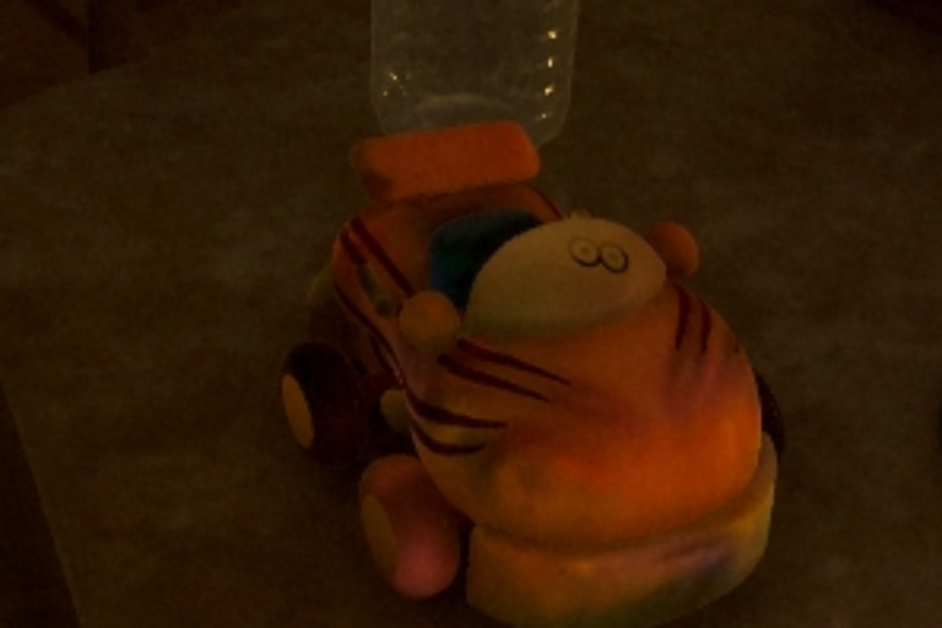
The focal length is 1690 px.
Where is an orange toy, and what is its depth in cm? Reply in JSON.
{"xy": [626, 420], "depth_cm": 33.9}
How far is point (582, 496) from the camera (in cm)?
33.5
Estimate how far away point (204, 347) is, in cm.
43.7
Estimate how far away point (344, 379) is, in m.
0.384
